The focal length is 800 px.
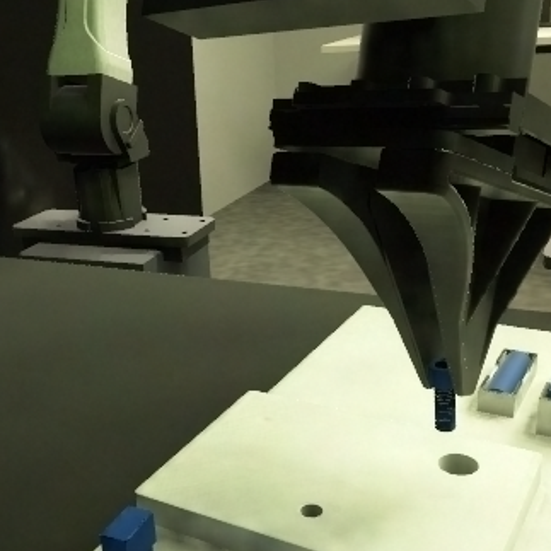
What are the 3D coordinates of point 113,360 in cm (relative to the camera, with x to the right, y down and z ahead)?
(-10.8, 5.7, 52.0)

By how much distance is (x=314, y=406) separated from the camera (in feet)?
1.349

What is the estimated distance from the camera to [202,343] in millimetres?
540

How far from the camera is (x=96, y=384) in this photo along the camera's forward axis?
48.8 cm

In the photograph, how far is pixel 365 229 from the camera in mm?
273

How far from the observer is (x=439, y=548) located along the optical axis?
30.5 centimetres

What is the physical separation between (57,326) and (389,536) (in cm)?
34.3

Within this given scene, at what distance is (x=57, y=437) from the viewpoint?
1.409 feet

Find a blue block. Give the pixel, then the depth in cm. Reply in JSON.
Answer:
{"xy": [123, 534], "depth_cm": 29.9}

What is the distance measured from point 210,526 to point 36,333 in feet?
0.947

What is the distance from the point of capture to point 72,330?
572 mm

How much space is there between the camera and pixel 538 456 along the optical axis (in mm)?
362

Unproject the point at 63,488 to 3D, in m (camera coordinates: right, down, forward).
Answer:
(-0.104, 0.105, 0.383)
